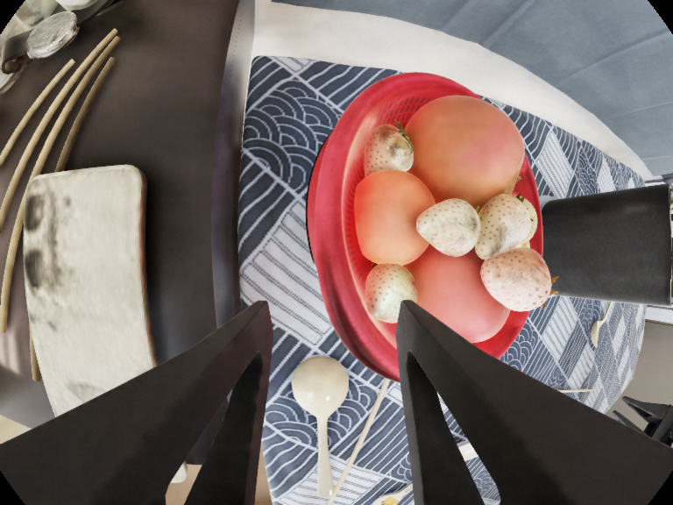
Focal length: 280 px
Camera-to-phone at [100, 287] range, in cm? 8.9 cm
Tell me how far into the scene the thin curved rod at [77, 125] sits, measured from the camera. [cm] 8.8 cm
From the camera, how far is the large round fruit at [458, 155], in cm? 11.4 cm
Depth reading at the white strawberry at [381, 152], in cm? 13.1 cm
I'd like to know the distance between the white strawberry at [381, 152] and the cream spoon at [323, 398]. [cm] 16.2 cm
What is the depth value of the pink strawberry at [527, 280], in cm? 10.1 cm
